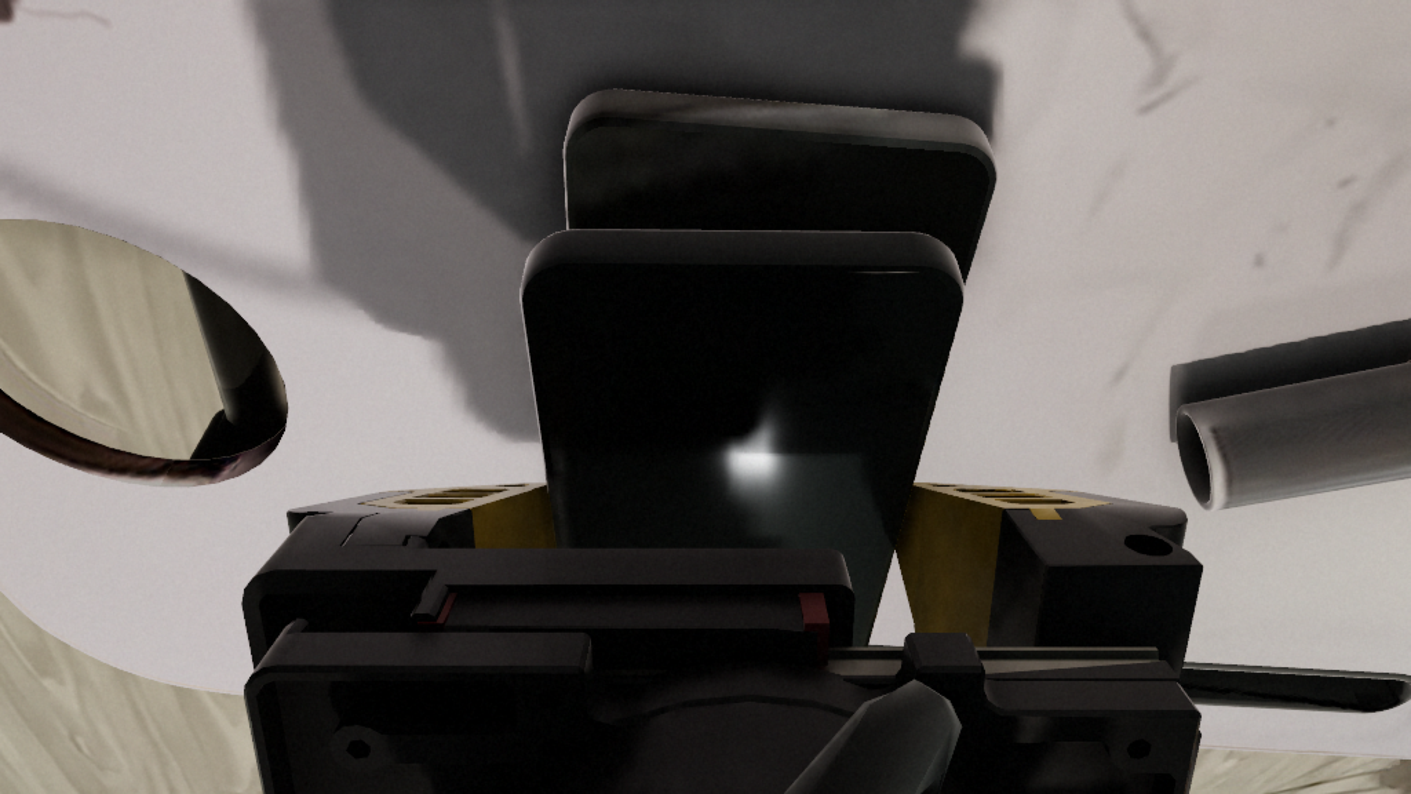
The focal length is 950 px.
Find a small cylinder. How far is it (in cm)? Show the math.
Pixel: (1247, 432)
Edges: (1290, 384), (1312, 494)
Size in pixels = sqrt((1312 - 1290)^2 + (494 - 384)^2) = 112 px
Physical size: about 2.5 cm
Distance from the camera = focal length * physical size / size in pixels = 950 * 2.5 / 112 = 21.2 cm
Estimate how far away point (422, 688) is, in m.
0.10
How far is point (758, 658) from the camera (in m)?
0.10
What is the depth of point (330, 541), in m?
0.12
